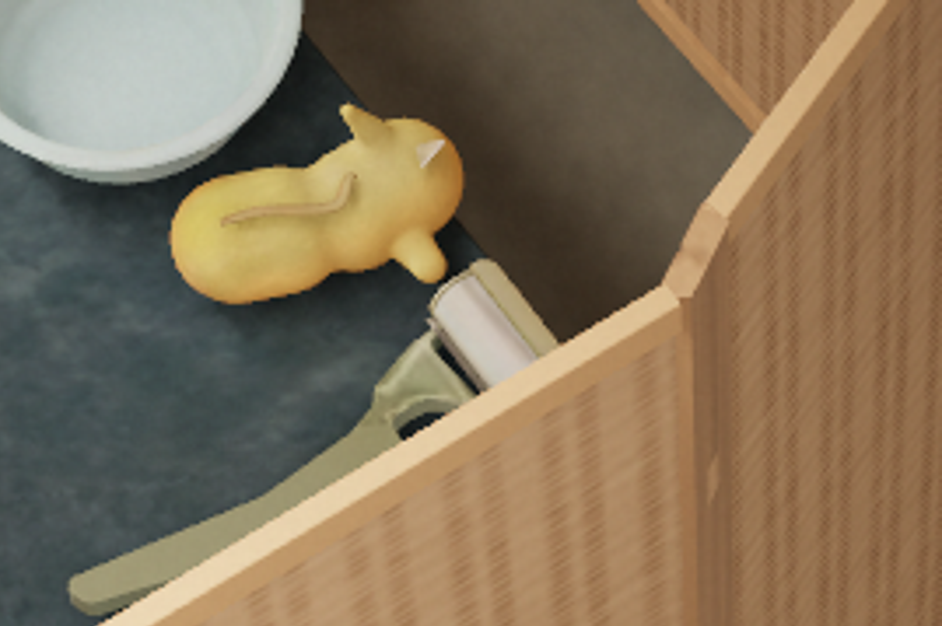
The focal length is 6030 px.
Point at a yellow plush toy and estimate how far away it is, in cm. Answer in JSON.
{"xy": [407, 173], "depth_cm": 435.9}
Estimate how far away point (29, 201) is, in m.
4.489
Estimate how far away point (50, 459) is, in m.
4.391
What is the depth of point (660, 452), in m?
3.375
